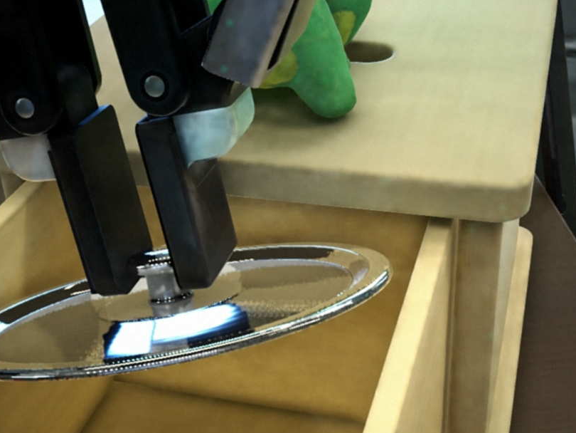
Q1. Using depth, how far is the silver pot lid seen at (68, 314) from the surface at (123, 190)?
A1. 0.032 m.

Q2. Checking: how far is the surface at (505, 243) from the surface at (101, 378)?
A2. 0.132 m.

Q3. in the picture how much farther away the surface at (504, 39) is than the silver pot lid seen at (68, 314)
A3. 0.072 m.

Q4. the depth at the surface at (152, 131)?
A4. 0.191 m.

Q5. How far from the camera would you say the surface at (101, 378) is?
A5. 0.305 m.

